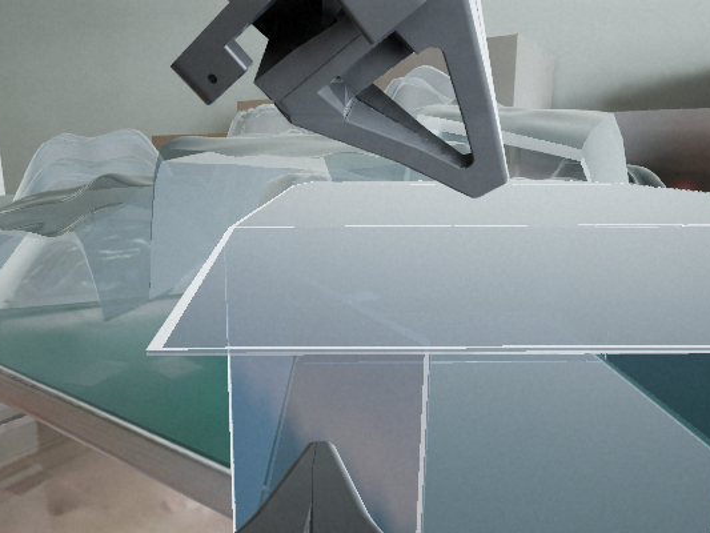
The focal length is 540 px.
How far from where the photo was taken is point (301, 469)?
0.272ft

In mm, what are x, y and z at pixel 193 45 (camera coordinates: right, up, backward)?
(-39, 54, -130)

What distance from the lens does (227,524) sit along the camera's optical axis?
1261 millimetres

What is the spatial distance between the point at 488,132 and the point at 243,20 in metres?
0.088

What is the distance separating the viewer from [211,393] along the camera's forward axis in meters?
0.262

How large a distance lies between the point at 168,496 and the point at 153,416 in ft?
4.254

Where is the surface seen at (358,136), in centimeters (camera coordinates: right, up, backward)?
(0.1, 4.3, -17.8)

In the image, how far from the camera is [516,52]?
1519 mm

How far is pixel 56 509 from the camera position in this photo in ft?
4.284

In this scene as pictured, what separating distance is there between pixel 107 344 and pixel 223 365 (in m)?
0.087

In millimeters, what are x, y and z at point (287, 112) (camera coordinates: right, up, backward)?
(-21, 48, -168)

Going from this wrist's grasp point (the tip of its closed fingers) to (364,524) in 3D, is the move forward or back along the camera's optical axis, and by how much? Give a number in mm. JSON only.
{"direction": "back", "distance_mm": 37}

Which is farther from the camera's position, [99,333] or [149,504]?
[149,504]

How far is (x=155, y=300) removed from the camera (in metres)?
0.429

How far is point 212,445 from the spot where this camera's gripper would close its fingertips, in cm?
12.9

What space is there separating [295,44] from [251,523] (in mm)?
139

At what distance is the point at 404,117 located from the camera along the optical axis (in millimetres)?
191

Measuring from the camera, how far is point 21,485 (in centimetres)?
139.9

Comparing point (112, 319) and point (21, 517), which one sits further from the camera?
point (21, 517)

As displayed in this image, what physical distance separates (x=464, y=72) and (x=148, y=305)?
0.332m

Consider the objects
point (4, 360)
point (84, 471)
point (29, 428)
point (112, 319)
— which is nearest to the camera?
point (4, 360)

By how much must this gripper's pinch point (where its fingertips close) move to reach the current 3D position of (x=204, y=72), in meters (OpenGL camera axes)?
(-0.031, 0.087, -0.032)

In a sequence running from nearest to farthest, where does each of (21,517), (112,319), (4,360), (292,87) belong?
(292,87)
(4,360)
(112,319)
(21,517)

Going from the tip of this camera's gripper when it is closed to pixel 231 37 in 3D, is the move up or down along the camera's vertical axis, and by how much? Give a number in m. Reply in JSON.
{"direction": "up", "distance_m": 0.093}

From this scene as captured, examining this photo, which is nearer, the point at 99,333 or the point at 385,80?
the point at 99,333

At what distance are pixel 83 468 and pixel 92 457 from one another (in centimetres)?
5.4

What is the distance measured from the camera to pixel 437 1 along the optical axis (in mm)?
139
